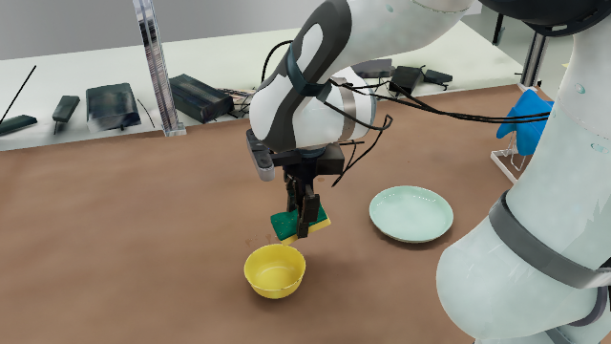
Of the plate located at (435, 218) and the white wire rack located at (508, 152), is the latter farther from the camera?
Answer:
yes
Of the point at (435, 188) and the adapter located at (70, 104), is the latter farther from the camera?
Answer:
yes
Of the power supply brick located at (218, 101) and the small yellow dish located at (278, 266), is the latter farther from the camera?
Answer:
no
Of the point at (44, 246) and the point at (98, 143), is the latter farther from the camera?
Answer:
yes
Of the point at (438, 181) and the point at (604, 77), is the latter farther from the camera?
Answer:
no
